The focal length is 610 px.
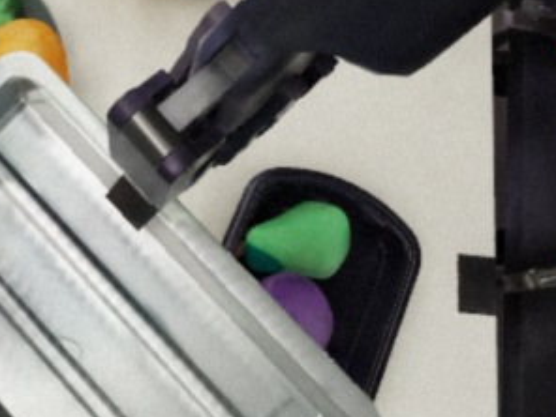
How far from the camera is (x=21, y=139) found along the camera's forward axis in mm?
256

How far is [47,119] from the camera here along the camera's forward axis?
25.3 cm

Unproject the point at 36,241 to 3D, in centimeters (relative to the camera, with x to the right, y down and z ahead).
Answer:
(-10.7, 1.5, 25.7)

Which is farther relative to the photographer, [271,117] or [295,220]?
[295,220]

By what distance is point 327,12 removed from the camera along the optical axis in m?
0.150

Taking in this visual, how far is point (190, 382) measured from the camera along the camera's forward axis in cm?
26.1

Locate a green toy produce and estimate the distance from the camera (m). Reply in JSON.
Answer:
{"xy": [314, 254], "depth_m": 0.476}

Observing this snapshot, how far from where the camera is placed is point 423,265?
0.561 m

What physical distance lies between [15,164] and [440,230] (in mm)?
406

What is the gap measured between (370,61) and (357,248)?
0.393m

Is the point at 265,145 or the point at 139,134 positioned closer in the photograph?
the point at 139,134

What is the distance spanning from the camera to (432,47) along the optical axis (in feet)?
0.540

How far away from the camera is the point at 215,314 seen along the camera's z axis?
0.264 metres

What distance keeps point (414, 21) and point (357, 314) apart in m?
0.406

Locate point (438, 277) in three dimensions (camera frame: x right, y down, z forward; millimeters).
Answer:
(131, 57, 563)

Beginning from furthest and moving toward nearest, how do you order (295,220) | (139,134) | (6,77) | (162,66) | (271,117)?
1. (162,66)
2. (295,220)
3. (6,77)
4. (271,117)
5. (139,134)

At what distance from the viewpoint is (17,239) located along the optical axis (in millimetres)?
256

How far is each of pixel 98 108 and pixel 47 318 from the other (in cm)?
29.0
